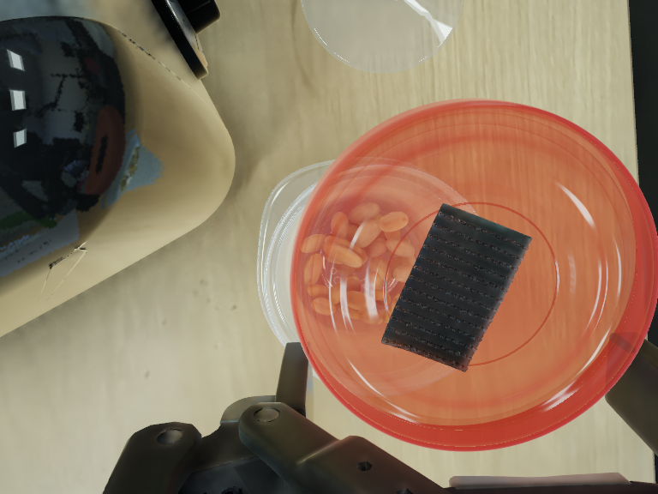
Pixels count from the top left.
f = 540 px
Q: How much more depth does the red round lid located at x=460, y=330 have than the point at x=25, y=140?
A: 5.2 centimeters.
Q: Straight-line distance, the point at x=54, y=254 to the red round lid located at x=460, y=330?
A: 9.7 centimeters.
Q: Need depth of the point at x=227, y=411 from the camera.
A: 12.3 centimeters.
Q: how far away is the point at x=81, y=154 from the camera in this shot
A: 9.6 centimeters.
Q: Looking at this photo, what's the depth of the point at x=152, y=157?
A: 12.1 centimeters.
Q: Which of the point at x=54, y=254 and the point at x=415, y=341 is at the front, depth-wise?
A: The point at x=54, y=254.
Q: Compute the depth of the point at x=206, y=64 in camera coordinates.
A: 21.5 centimeters.
